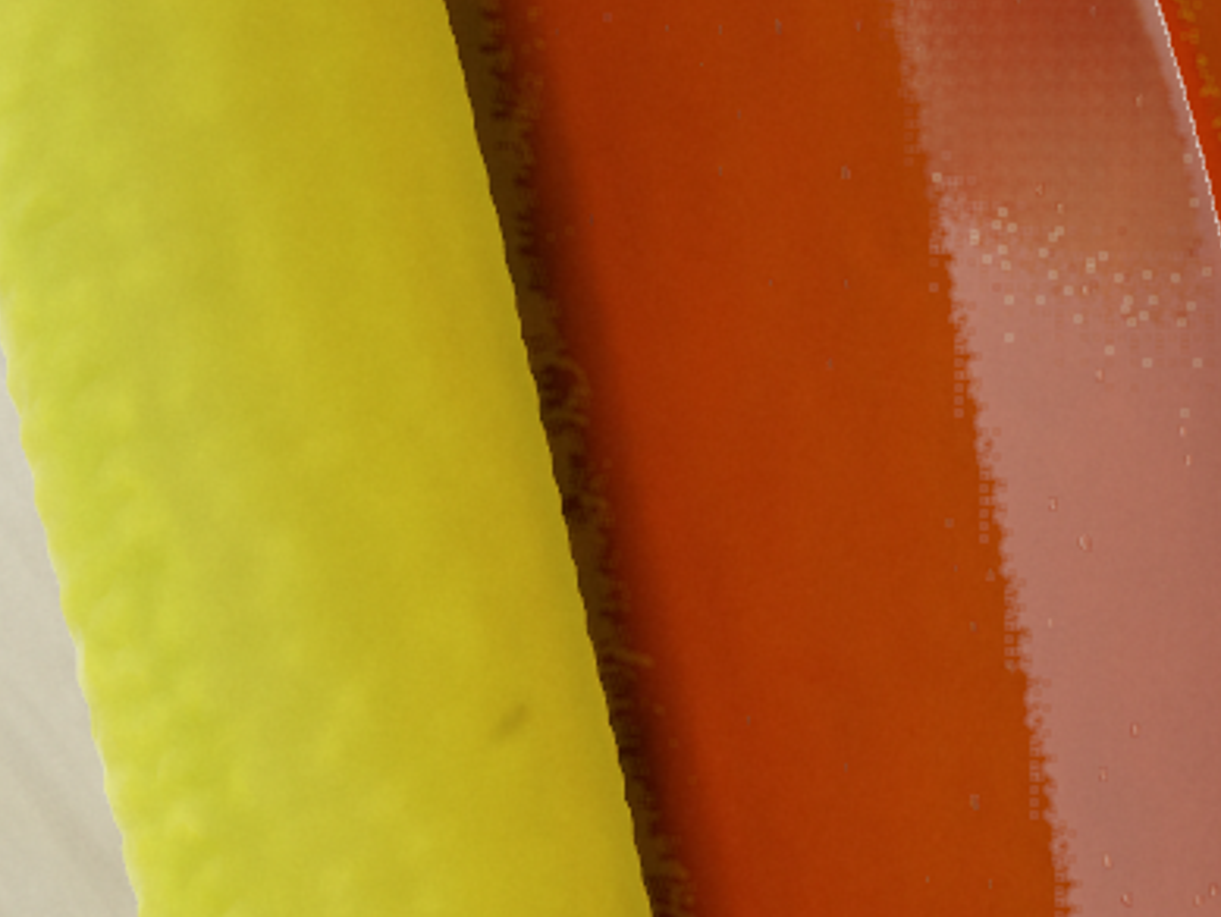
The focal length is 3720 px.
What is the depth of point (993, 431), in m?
0.241
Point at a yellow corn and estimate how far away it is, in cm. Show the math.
Location: (252, 86)
Edge pixels: (116, 823), (608, 711)
Apparent size = √((608 - 116)² + (823 - 711)²) = 505 px
Real size ≈ 4.1 cm
Depth = focal length × real size / apparent size = 3720 × 4.1 / 505 = 30.2 cm
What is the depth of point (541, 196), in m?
0.309
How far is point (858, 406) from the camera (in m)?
0.259
